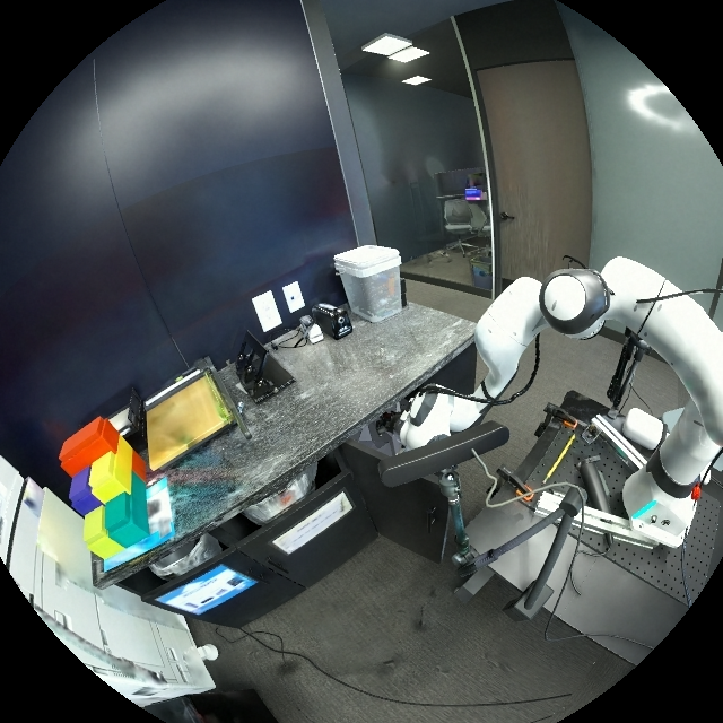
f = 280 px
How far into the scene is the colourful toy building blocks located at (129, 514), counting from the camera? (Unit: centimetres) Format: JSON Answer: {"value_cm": 44.2}
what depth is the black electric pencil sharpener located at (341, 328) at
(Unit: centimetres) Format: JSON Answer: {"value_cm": 102.1}
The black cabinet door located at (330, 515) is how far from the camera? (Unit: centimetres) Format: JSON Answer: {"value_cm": 80.3}
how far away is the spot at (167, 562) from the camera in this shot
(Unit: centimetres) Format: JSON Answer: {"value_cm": 62.1}
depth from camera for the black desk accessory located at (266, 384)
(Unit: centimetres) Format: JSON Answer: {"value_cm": 81.3}
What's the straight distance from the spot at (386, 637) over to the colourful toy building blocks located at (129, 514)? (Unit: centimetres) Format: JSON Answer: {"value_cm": 107.4}
